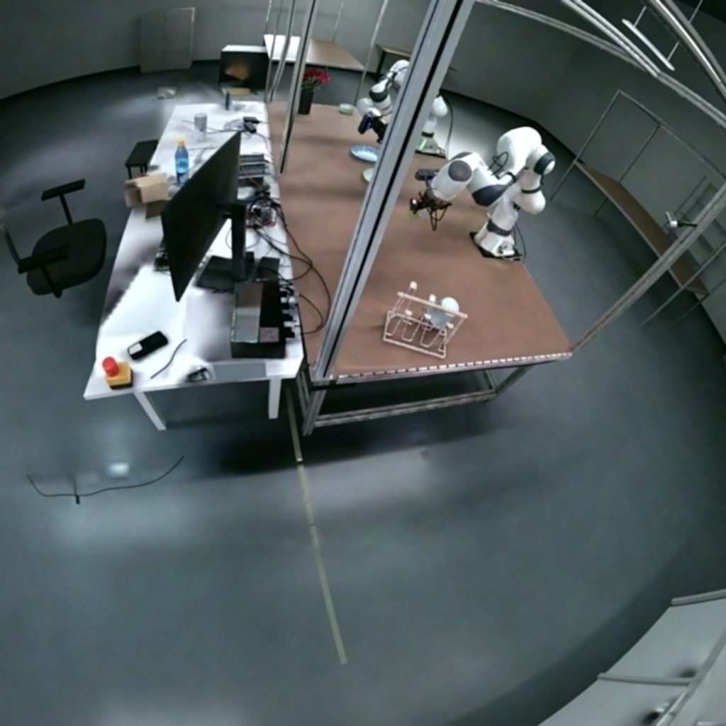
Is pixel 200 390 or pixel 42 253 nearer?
pixel 42 253

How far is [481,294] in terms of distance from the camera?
4.892 feet

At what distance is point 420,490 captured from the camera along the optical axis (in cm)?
171.4

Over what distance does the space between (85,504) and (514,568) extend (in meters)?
2.16

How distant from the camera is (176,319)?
1.07 m

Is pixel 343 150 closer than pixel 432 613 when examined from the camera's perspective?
No

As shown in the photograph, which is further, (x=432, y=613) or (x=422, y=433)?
(x=422, y=433)

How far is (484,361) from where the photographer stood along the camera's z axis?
1291mm

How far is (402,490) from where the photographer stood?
1.70 metres

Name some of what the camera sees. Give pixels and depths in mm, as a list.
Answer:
- stop switch (118, 372): 858 mm
- light brown carton (156, 183): 1271 mm
- computer (253, 313): 1047 mm
- phone (152, 344): 986 mm
- screen (195, 198): 812 mm
- white cup rack (400, 295): 1106 mm

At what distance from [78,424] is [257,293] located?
4.134ft

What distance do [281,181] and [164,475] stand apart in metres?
1.50

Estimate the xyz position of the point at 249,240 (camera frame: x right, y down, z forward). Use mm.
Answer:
(-448, -485, 1331)

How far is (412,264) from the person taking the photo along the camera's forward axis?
1.47 metres

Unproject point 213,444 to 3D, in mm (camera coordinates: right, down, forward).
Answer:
(-707, 386, 1575)

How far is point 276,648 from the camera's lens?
116.5cm

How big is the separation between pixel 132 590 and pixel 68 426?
0.87 m

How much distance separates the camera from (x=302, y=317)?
1187mm
